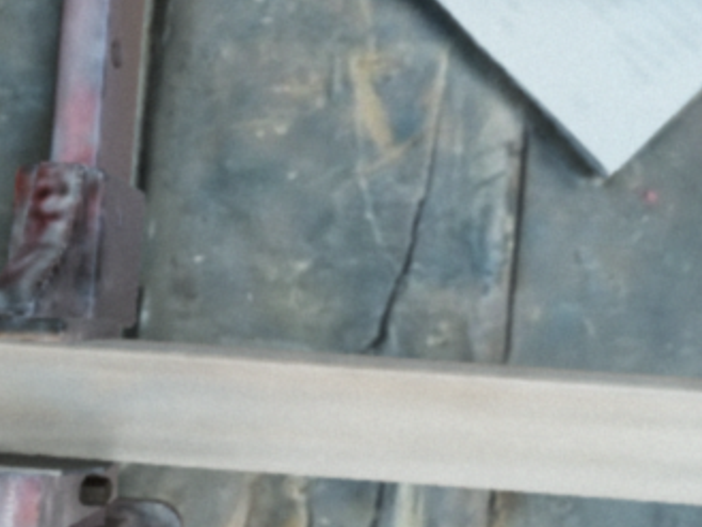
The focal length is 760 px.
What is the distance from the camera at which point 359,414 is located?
0.20 meters

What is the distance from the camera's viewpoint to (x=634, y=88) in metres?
0.31

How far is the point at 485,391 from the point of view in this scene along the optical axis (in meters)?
0.19

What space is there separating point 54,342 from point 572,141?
0.21m

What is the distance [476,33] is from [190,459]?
21.1cm

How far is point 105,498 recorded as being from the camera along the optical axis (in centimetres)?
26.7

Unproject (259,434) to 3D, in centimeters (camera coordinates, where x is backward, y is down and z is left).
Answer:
(-19.7, 4.4, 2.3)

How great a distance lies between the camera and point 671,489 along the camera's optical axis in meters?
0.19

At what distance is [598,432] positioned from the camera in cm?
18.9

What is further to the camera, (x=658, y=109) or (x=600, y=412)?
(x=658, y=109)

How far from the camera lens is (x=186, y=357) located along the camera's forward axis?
20.0cm

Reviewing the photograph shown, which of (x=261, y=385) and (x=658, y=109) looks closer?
(x=261, y=385)

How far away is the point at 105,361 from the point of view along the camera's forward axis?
202mm

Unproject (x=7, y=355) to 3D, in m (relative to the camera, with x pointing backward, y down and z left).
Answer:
(-0.205, 0.024, 0.089)

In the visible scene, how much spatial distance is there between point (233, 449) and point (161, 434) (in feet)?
0.06

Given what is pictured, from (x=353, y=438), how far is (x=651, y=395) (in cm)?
7.7
